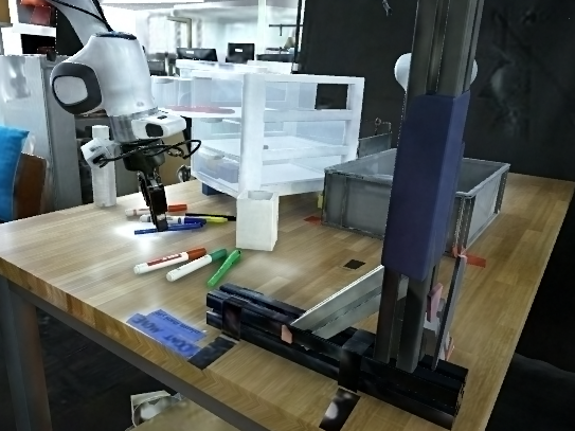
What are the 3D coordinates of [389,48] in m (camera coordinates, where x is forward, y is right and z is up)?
(1.860, 0.413, 0.682)

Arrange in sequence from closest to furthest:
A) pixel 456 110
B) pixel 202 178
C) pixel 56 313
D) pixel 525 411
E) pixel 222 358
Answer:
pixel 456 110, pixel 222 358, pixel 56 313, pixel 202 178, pixel 525 411

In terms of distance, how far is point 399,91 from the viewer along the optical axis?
187.2cm

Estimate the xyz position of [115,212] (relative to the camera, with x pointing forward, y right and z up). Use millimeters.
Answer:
(984, -382, 7)

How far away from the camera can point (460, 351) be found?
549 millimetres

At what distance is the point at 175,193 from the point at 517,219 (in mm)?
843

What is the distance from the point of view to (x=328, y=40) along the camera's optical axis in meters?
1.99

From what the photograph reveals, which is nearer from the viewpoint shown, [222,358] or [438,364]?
[438,364]

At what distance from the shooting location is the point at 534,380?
173.5cm

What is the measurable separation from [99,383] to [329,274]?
120.4 cm

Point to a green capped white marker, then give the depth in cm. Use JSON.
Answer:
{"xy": [208, 258], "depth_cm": 73.9}

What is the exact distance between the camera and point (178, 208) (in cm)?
100.5

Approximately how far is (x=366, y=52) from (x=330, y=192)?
117.9 cm

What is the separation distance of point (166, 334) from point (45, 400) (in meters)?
0.55

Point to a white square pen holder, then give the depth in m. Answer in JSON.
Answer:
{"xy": [263, 229], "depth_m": 0.803}

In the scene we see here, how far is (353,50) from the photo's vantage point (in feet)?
6.38

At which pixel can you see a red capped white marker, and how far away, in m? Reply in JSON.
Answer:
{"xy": [138, 268], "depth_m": 0.687}

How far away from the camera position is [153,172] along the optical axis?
0.80 meters

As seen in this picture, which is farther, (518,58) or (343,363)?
(518,58)

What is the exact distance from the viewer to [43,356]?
1.68 meters
